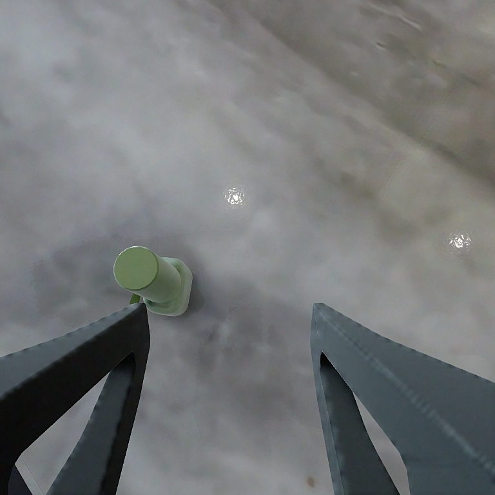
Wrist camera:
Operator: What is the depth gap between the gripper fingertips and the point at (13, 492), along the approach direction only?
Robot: 111 mm.
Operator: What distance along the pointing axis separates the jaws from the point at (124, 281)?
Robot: 41 mm.
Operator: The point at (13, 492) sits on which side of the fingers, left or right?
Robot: Left.
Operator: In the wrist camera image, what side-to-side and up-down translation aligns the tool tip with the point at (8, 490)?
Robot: 190 mm to the left, 246 mm down.
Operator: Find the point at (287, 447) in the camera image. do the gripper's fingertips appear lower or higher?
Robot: Higher.
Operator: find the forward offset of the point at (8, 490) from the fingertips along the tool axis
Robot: 112 mm.
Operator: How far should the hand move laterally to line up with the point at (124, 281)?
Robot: 44 mm to the left.
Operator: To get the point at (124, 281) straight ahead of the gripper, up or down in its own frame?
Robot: Down.
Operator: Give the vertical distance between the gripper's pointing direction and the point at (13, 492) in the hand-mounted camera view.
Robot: 248 mm down.
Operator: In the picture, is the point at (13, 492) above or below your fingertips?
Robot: Below.
